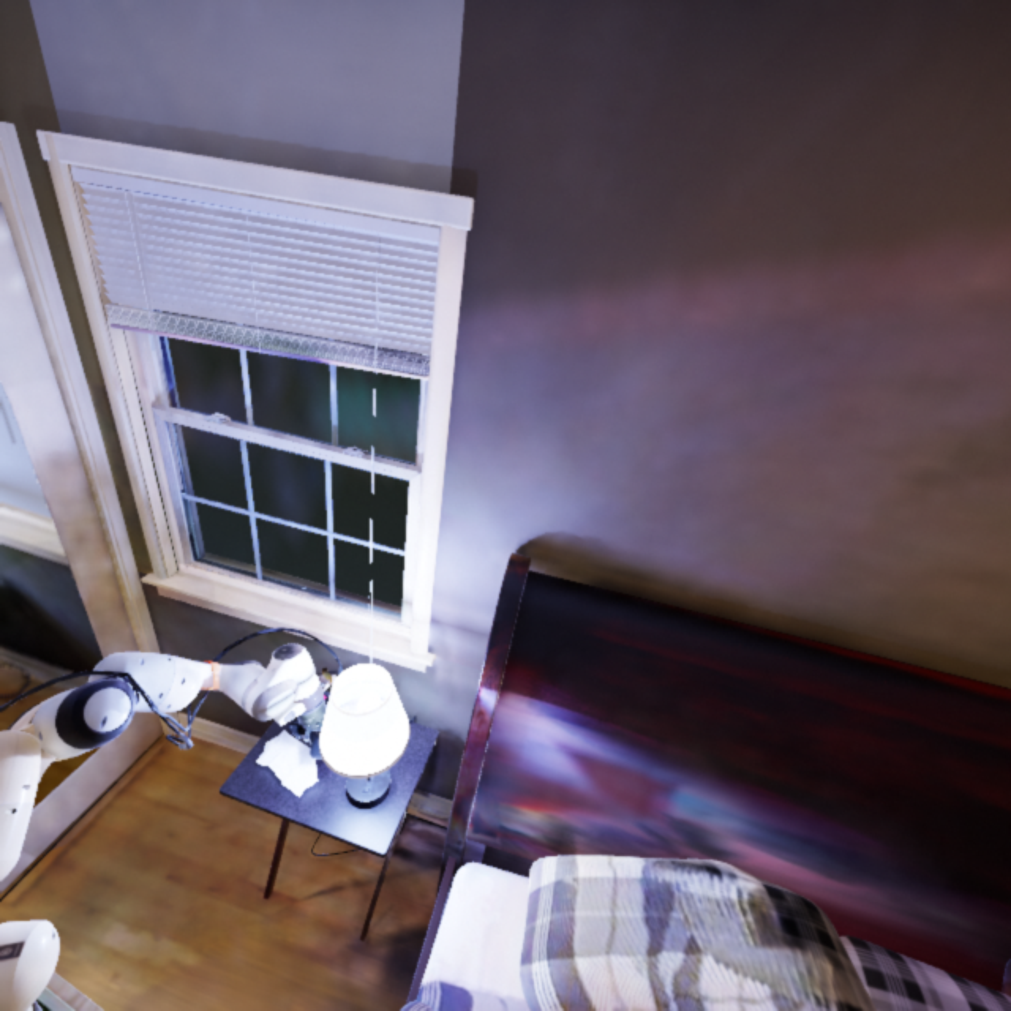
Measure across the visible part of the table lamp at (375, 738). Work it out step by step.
Physical size ≈ 21.0 cm
Edges: (322, 725), (407, 747)
Size in the image = √((407 − 322)² + (747 − 725)²) = 88 px
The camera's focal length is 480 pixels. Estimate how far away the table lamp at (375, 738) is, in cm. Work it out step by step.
Distance from the camera = focal length × physical size / size in the image = 480 × 21.0 / 88 = 114.5 cm
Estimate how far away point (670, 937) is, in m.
0.975
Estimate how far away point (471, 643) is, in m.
1.461
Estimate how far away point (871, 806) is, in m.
1.106
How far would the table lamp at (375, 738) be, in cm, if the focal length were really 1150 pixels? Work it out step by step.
Distance from the camera = focal length × physical size / size in the image = 1150 × 21.0 / 88 = 274.4 cm
